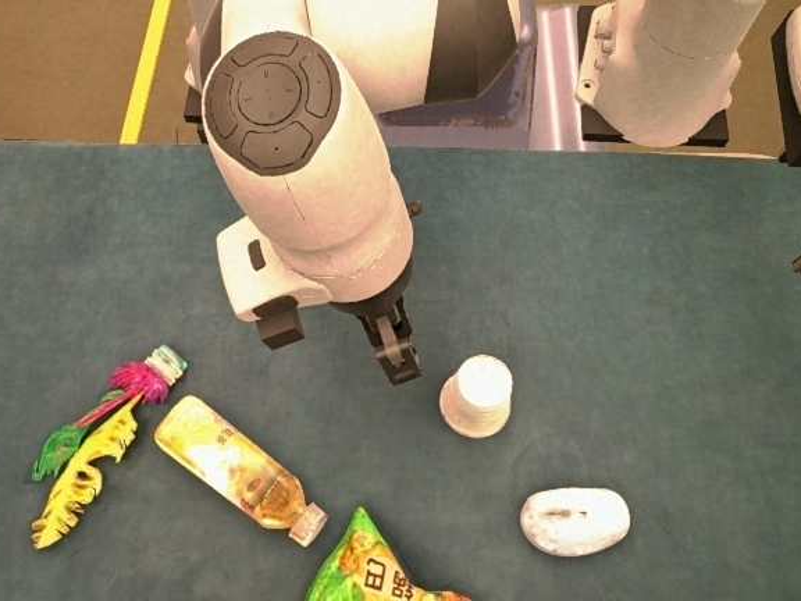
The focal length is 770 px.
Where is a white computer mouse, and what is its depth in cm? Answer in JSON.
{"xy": [602, 519], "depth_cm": 74.8}
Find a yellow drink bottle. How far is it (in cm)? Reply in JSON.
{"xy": [220, 461], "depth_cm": 76.4}
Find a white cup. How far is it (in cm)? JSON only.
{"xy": [488, 397], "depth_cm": 75.8}
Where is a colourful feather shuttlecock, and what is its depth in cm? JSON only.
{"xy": [61, 443], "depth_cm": 83.2}
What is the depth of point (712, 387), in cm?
82.8
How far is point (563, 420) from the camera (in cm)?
82.2
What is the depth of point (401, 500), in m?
0.798
